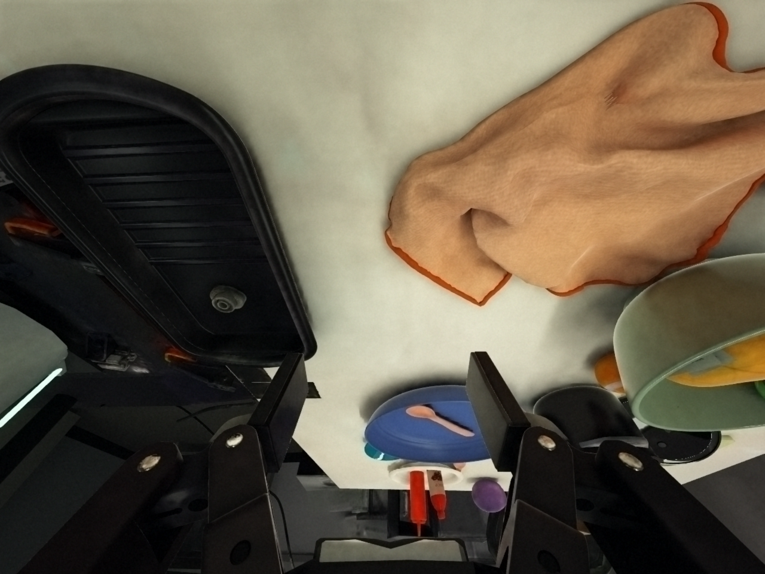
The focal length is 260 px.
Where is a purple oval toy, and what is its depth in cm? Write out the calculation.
Location: (488, 489)
Edges: (476, 505), (501, 486)
Span in the image = √((501 - 476)² + (505 - 486)²) = 31 px
Actual span ≈ 7.6 cm
Distance = focal length × actual span / span in the image = 260 × 7.6 / 31 = 63.7 cm
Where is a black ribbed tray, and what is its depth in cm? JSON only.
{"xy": [155, 167], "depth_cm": 17.4}
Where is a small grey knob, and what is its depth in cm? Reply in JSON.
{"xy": [227, 295], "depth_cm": 23.4}
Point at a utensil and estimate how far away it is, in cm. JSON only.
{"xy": [420, 413], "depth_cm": 39.6}
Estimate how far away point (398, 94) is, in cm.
14.5
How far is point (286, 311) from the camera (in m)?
0.266
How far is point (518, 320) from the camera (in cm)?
26.7
